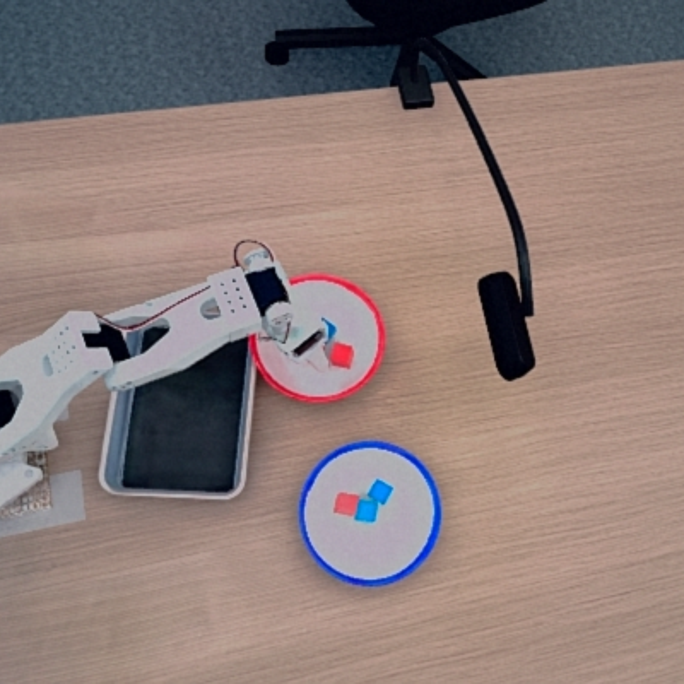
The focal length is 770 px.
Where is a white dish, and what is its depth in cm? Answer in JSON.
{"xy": [353, 561], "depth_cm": 76.7}
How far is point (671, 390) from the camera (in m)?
0.890
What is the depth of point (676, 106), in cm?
101.7
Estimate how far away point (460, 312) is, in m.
0.882
